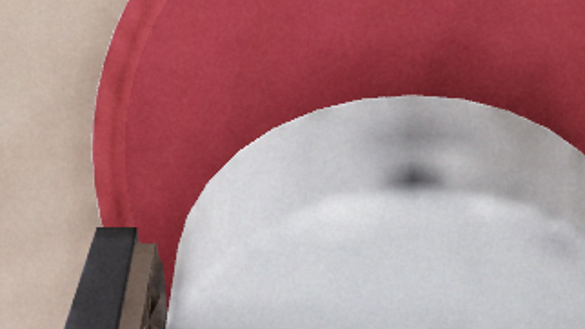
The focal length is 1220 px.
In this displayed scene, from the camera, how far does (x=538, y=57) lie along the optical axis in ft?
0.53

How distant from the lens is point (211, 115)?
0.16m

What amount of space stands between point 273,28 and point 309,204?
2.28 inches

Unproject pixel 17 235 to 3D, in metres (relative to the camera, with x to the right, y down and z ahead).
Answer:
(-0.038, 0.010, 0.172)

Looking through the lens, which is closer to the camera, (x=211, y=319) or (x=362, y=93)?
(x=211, y=319)

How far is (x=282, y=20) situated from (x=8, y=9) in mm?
37

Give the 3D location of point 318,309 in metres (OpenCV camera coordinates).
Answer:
(0.003, 0.014, 0.116)

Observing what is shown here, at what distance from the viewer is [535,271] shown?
0.11m

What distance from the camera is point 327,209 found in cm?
10.8

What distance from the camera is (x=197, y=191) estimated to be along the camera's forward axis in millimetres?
166

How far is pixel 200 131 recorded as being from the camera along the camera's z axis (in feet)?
0.54

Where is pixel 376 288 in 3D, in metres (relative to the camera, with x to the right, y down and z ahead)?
(0.008, 0.012, 0.113)

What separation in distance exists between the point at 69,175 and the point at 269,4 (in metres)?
0.04

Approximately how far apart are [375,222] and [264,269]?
12 millimetres

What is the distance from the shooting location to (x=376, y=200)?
4.21 inches

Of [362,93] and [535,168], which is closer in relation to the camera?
[535,168]

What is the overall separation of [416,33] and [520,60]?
14mm

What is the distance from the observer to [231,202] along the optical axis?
116 millimetres

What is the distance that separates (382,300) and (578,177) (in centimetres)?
2.2

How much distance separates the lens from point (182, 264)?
121 millimetres
